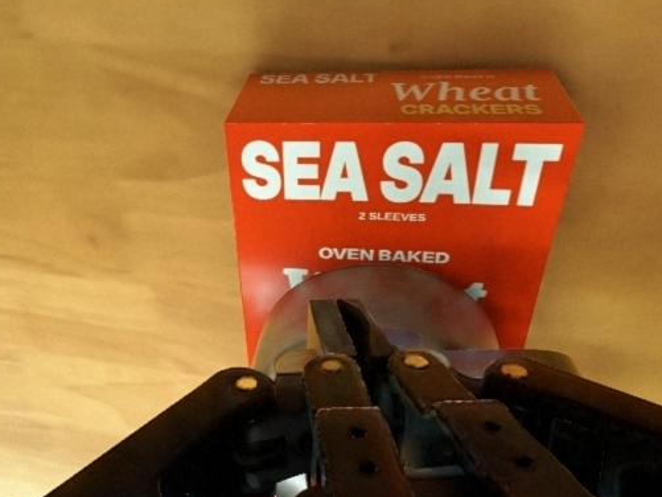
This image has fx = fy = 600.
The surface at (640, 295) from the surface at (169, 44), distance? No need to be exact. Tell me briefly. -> Just about 11 inches.
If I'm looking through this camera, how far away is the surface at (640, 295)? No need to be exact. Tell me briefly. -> Roughly 14 inches.
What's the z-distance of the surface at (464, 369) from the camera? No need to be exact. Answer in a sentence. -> The camera is 9 inches from the surface at (464, 369).
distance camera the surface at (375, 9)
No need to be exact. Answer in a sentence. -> That's 11 inches.
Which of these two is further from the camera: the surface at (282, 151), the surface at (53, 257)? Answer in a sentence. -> The surface at (53, 257) is more distant.
